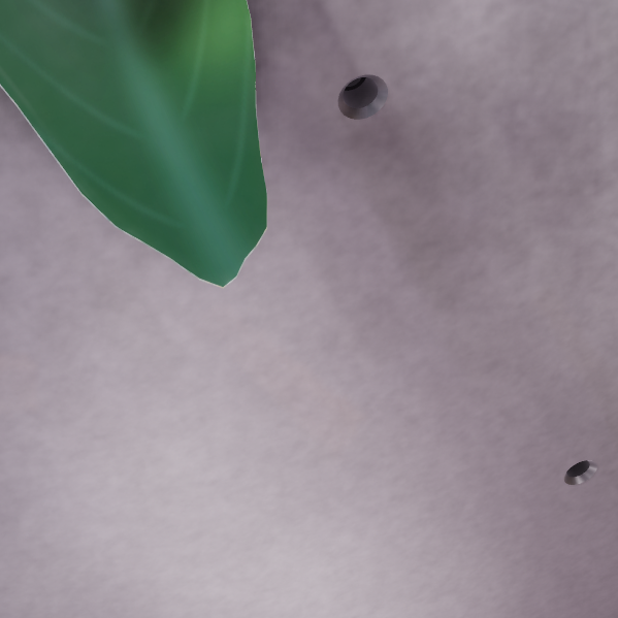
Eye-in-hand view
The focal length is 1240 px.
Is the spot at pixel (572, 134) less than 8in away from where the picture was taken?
no

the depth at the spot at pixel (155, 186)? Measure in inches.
9.9in.

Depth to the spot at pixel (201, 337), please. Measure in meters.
Approximately 0.337m.

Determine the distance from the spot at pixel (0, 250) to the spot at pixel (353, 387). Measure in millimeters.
Best guess: 119mm.

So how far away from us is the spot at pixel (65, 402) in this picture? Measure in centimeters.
The depth is 33.8cm.

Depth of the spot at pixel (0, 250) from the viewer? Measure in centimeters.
Its depth is about 29.7cm.

